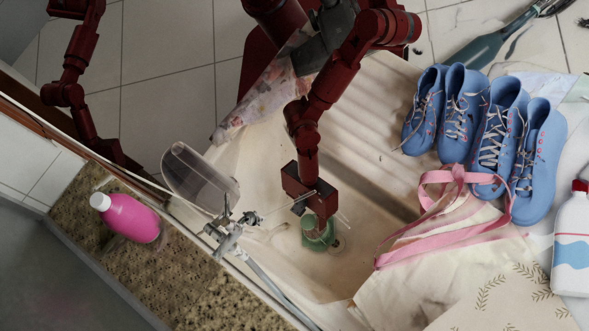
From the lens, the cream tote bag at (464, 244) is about 1.6 m away.
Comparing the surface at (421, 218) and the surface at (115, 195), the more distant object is the surface at (421, 218).
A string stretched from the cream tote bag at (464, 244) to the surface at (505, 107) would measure 0.3 m.
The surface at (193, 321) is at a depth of 1.3 m.
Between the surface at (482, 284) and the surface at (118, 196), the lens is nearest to the surface at (118, 196).
